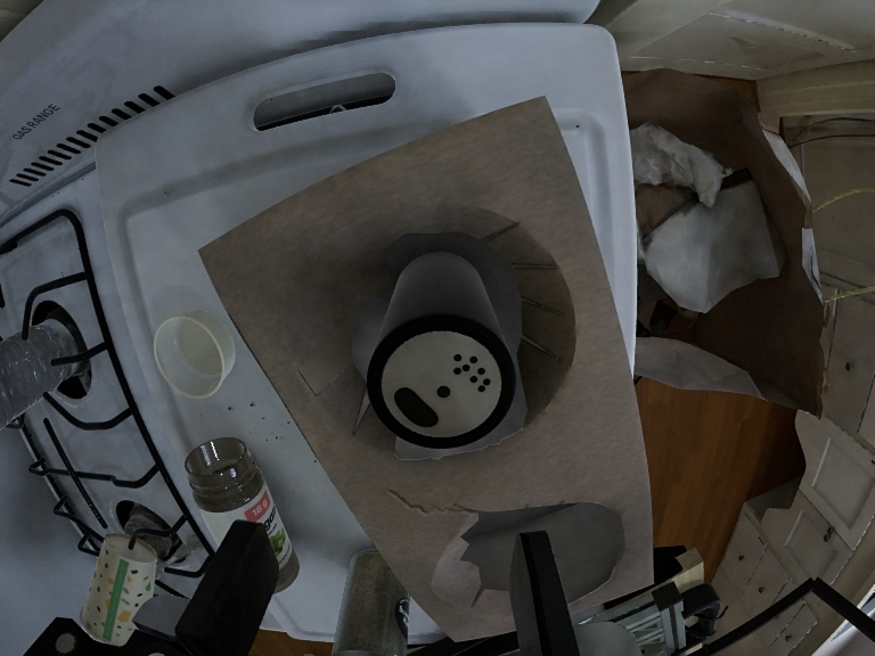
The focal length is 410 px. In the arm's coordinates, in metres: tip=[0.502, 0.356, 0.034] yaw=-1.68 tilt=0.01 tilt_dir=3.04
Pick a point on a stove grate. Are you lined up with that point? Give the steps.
Stove grate: at (62, 212)
Going straight down, the gripper lands at: (399, 460)
Error right in the image ≈ -0.272 m
Error up in the image ≈ 0.099 m
Image right, in the arm's axes = (cos(yaw), sin(yaw)) = (cos(-1.68), sin(-1.68)) = (-0.109, -0.994)
Image up, in the arm's axes = (-sin(yaw), cos(yaw)) = (0.994, -0.109)
Move = error right × image right + error up × image up = -0.272 × (-0.109, -0.994) + 0.099 × (0.994, -0.109) = (0.128, 0.260) m
Goal = tip + move = (0.502, 0.356) + (0.128, 0.260) = (0.630, 0.616) m
Distance to move = √(0.128² + 0.260²) = 0.290 m
Lined up (within 0.02 m)? 0.290 ≥ 0.02, so no
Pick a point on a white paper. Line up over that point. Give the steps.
White paper: at (683, 262)
Going straight down, the gripper lands at: (399, 460)
Error right in the image ≈ 0.247 m
Error up in the image ≈ 0.031 m
Image right, in the arm's axes = (cos(yaw), sin(yaw)) = (cos(-1.68), sin(-1.68)) = (-0.109, -0.994)
Image up, in the arm's axes = (-sin(yaw), cos(yaw)) = (0.994, -0.109)
Move = error right × image right + error up × image up = 0.247 × (-0.109, -0.994) + 0.031 × (0.994, -0.109) = (0.004, -0.249) m
Goal = tip + move = (0.502, 0.356) + (0.004, -0.249) = (0.506, 0.107) m
Distance to move = √(0.004² + (-0.249)²) = 0.249 m
Lined up before moving (within 0.02 m)? 0.249 ≥ 0.02, so no
